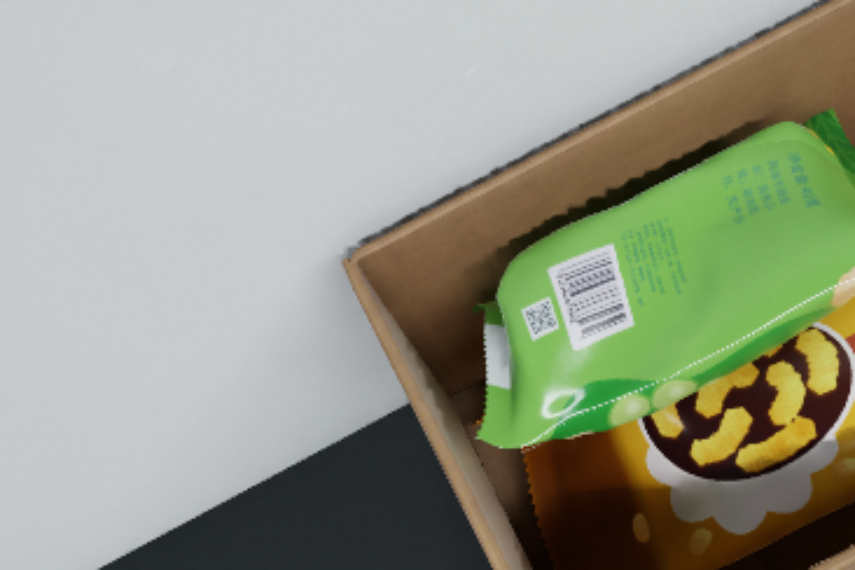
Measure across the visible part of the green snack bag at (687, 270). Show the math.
Physical size ≈ 8.3 cm
Opposite edges: (647, 189), (736, 368)
Size in the image = √((736 - 647)² + (368 - 189)²) = 200 px
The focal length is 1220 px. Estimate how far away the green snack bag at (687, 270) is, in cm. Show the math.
Depth = focal length × physical size / size in the image = 1220 × 8.3 / 200 = 50.6 cm
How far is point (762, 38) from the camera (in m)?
0.51
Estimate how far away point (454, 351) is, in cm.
59.1
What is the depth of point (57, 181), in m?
0.41
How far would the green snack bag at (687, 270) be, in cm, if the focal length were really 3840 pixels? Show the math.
Depth = focal length × physical size / size in the image = 3840 × 8.3 / 200 = 159.4 cm
